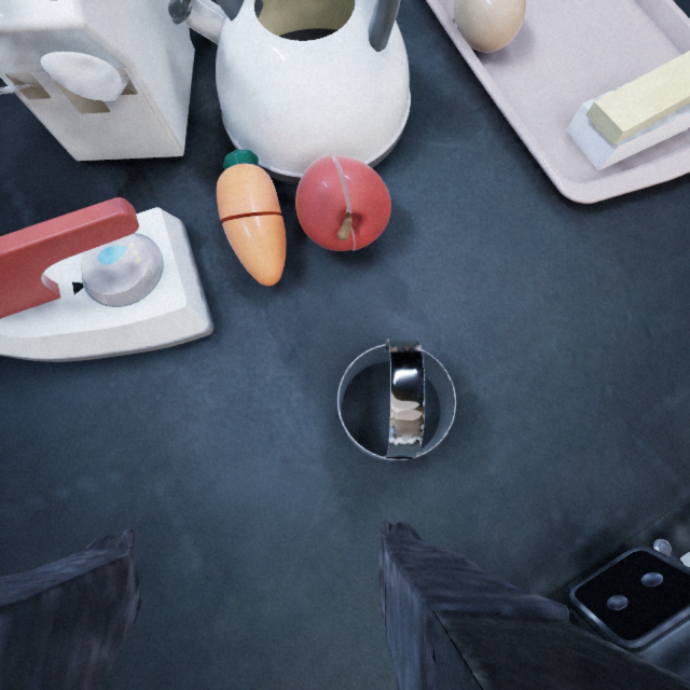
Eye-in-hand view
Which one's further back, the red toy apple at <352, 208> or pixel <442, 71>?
pixel <442, 71>
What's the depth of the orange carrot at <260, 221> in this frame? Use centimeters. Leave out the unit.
22.6
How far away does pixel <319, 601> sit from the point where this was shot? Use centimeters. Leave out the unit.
20.4
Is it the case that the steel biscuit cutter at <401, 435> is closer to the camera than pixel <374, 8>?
yes
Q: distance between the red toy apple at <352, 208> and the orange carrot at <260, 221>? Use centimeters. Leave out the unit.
5.1
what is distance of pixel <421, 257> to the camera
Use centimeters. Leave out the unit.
25.3
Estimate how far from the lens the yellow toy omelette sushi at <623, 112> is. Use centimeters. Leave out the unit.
23.6
